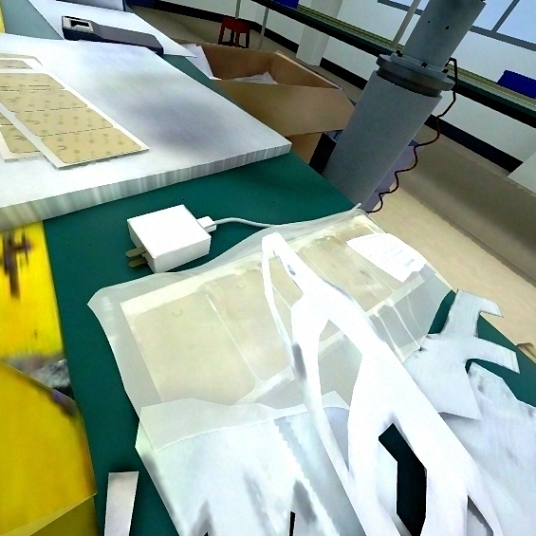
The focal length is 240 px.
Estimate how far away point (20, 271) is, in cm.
17.4
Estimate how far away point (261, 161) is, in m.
0.352
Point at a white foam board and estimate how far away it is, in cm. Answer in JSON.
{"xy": [187, 136], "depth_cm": 31.1}
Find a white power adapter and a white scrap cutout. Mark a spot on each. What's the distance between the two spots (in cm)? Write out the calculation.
White power adapter: at (158, 246), depth ~ 18.7 cm
White scrap cutout: at (460, 335), depth ~ 20.4 cm
Difference in the image plane ~ 26.4 cm
Depth difference = 20.4 - 18.7 = 1.7 cm
Distance = sqrt(difference in the image plane**2 + depth difference**2) = sqrt(26.4**2 + 1.7**2) = 26.5 cm
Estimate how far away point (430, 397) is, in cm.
15.4
